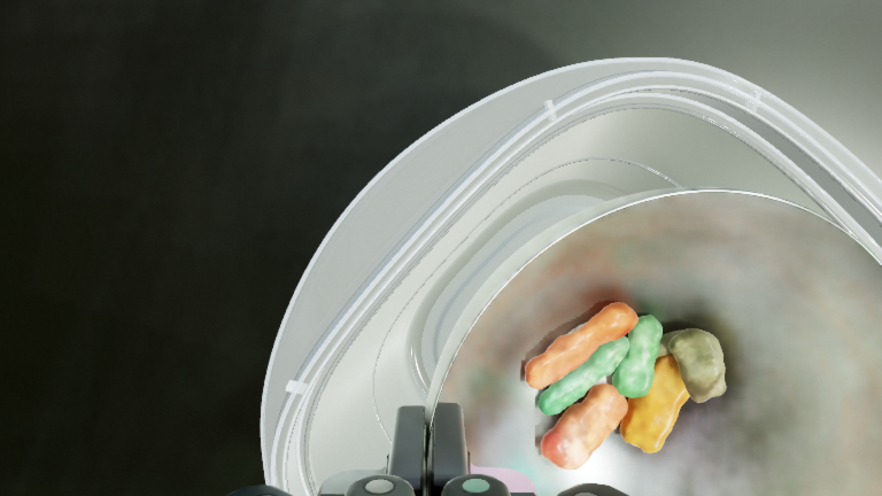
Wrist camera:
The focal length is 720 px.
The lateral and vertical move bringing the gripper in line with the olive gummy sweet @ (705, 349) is 3.1 in right and 0.4 in up.
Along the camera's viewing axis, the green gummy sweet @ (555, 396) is 8.3 in out.
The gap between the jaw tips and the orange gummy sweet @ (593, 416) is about 2.6 in.
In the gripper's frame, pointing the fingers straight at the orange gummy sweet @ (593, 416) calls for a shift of 1.9 in right and 0.5 in down.
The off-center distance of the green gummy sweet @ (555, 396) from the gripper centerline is 1.4 in right.
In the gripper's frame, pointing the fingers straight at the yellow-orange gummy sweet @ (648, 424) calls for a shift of 2.5 in right and 0.6 in down.
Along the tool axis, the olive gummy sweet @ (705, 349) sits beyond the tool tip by 1.6 in.
